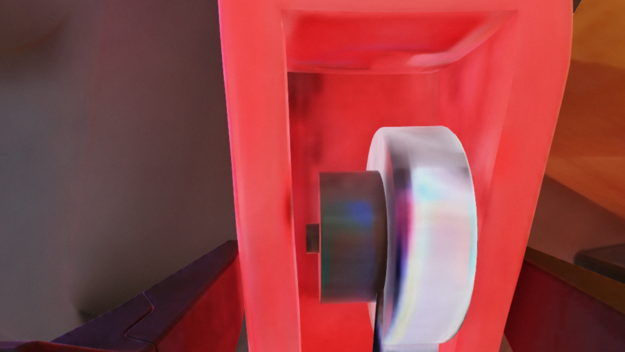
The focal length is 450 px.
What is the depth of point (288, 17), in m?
0.071
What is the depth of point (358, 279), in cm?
7.7
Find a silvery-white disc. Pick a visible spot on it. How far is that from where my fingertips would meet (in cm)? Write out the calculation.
Where the fingertips would meet: pixel (358, 259), depth ≈ 11.3 cm
Silvery-white disc: pixel (397, 236), depth ≈ 6.7 cm
Ahead = object depth − fingertip depth = 6.7 − 11.3 = -4.6 cm
Right of the fingertips ≈ 0.2 cm
Down from the fingertips ≈ -0.6 cm
Straight-line distance = √(ahead² + right² + down²) = √((-4.6)² + 0.2² + (-0.6)²) = 4.6 cm
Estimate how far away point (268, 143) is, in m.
0.073
